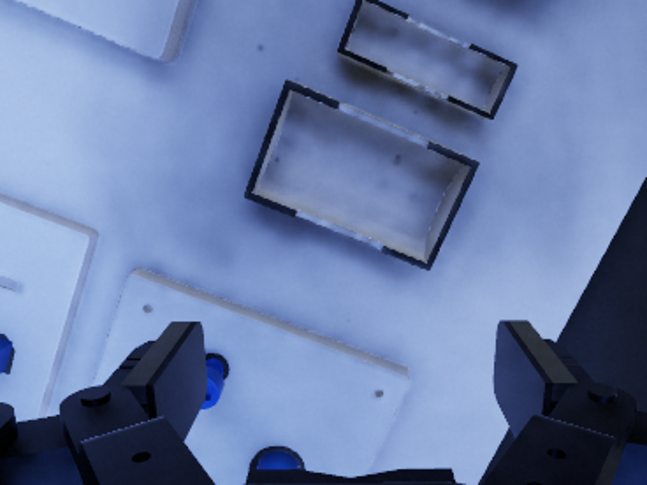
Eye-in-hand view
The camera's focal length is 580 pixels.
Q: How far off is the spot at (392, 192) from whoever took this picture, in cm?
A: I'd estimate 20.6 centimeters.
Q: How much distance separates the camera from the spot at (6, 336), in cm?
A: The spot at (6, 336) sits about 21.6 centimeters away.
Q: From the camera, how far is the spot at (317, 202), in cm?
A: I'd say 20.0 centimeters.
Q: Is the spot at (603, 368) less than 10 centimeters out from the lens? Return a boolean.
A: false
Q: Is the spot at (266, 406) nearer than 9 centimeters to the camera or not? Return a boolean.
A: false
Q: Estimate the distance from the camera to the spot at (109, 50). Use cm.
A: Depth: 20.0 centimeters.
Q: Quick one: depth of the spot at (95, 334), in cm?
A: Depth: 22.4 centimeters.
